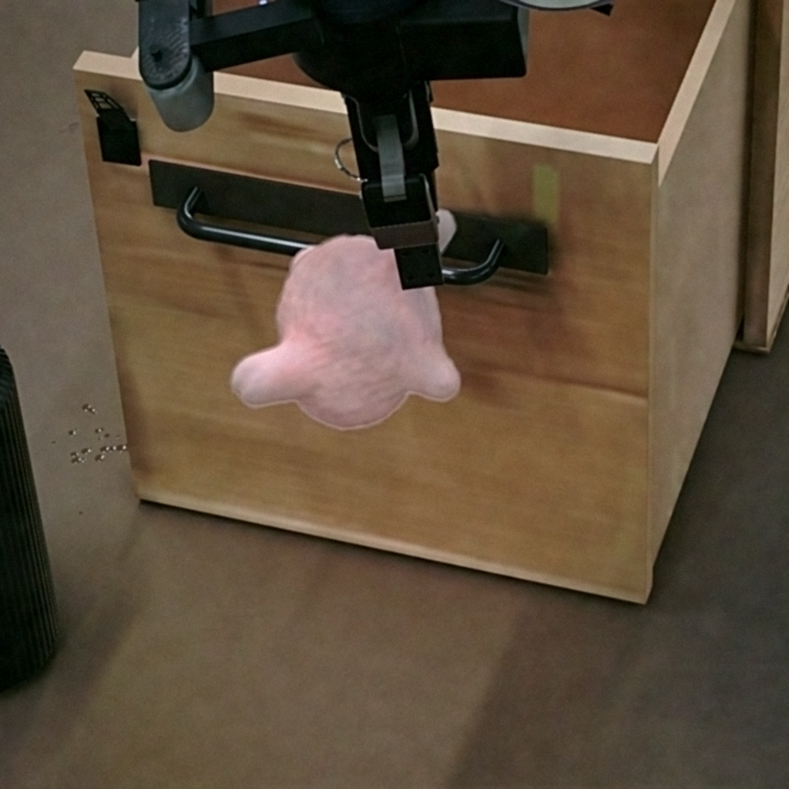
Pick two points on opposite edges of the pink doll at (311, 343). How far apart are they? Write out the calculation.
Actual size ≈ 9.9 cm
Edges: (232, 368), (439, 305)
Size in the image = √((439 − 232)² + (368 − 305)²) = 216 px
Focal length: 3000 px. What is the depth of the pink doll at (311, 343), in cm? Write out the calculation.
Distance = focal length × actual size ÷ size in the image = 3000 × 9.9 ÷ 216 = 137.5 cm
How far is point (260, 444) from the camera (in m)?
1.65
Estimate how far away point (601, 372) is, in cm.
152.9
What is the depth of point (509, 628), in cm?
164.0
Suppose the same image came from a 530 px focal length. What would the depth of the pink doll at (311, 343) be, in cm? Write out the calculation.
Distance = focal length × actual size ÷ size in the image = 530 × 9.9 ÷ 216 = 24.3 cm
